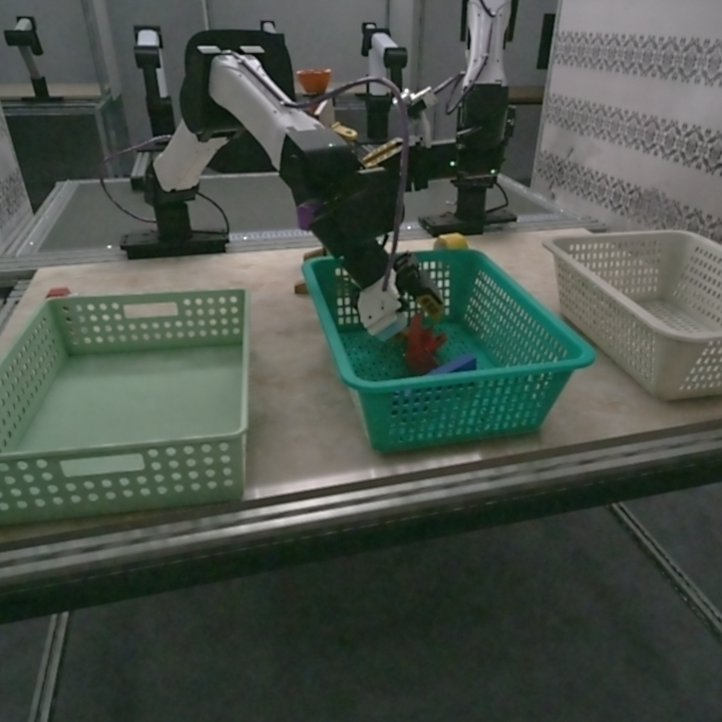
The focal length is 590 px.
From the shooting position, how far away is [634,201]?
1238mm

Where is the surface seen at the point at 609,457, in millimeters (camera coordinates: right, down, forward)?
(272, 105, 634)

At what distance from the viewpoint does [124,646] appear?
4.206 feet

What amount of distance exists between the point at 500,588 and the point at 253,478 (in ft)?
3.360

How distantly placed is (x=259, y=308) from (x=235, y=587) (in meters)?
0.800

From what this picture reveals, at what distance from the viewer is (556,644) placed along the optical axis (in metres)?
1.269

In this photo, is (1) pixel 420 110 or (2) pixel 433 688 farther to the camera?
(2) pixel 433 688

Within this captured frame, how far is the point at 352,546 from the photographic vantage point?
60.7 centimetres

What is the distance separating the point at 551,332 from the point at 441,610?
928mm

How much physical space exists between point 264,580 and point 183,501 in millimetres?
974

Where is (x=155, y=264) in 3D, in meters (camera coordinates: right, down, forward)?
(-0.374, -0.174, 1.105)

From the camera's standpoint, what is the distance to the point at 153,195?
108.2 cm

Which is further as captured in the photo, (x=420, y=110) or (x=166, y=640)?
(x=166, y=640)

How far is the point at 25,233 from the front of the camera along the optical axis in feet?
4.144

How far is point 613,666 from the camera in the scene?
4.008ft

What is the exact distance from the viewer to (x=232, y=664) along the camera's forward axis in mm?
1241

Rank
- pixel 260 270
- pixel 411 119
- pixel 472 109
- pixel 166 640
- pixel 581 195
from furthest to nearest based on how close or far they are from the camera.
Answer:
pixel 581 195 → pixel 166 640 → pixel 260 270 → pixel 411 119 → pixel 472 109
